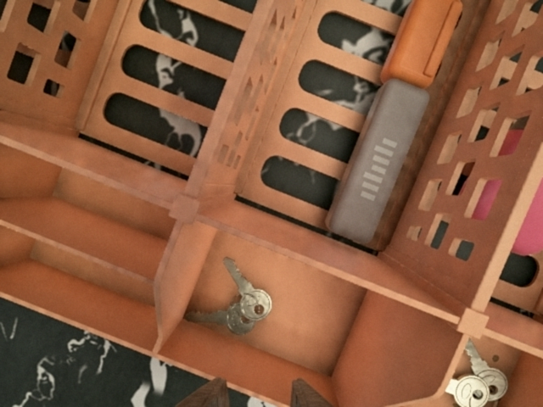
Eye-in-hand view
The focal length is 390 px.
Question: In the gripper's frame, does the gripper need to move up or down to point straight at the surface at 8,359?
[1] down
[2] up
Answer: 1

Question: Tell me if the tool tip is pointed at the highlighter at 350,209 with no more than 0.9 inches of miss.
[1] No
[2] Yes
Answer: 1

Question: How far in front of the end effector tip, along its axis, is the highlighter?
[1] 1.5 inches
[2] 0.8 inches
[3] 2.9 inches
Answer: 3

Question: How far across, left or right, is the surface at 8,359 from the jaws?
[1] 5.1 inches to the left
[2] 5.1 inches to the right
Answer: 1

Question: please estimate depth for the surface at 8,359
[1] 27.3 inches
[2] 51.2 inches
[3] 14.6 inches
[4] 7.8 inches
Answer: 4

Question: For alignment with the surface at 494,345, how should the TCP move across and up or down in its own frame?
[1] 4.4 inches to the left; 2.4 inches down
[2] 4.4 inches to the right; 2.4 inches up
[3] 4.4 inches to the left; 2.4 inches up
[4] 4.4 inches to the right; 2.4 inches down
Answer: 4

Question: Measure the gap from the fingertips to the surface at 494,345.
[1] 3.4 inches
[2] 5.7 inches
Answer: 2

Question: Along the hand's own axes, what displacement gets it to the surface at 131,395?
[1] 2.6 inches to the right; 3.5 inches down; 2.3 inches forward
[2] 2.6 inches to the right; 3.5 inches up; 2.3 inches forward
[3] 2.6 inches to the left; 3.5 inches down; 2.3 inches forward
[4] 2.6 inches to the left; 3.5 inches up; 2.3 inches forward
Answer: 3

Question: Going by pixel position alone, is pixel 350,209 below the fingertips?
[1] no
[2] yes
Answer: 1

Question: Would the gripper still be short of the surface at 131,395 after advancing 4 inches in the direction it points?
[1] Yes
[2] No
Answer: 2

